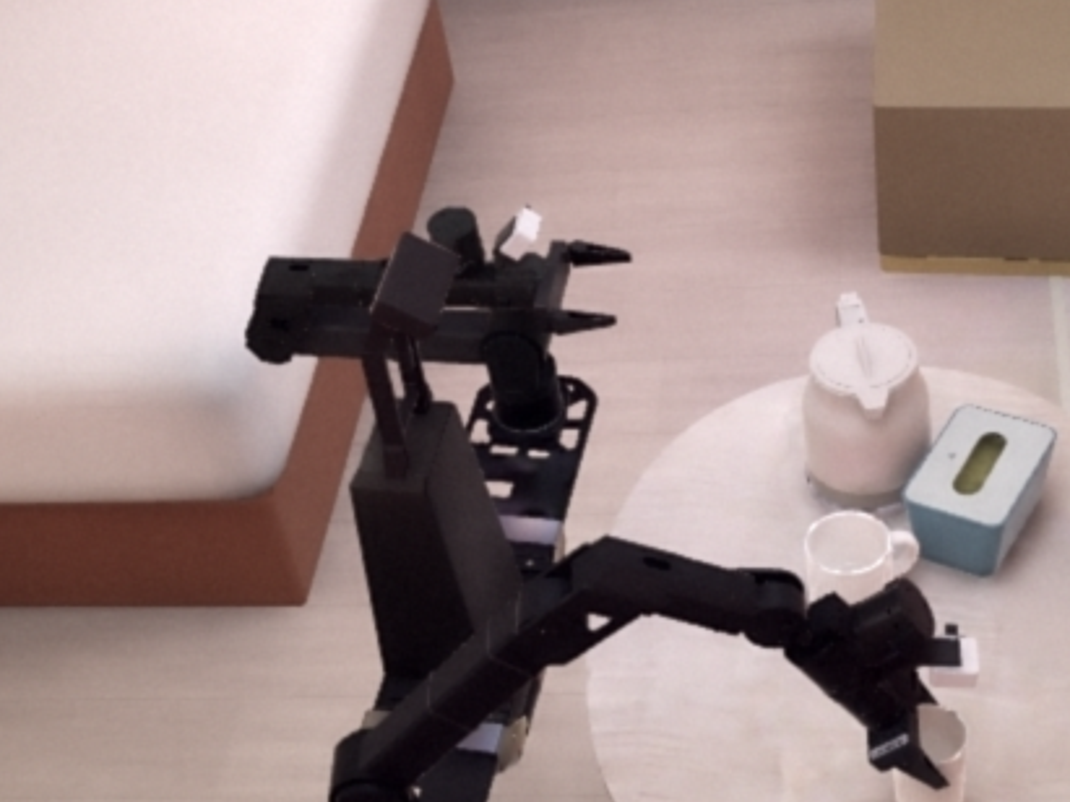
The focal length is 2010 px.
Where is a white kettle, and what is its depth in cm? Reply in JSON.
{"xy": [857, 402], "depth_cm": 213.5}
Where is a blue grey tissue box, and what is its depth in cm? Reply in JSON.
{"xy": [985, 548], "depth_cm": 212.2}
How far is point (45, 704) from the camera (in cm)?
325.7
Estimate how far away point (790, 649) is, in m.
1.767
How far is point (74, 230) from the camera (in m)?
3.196
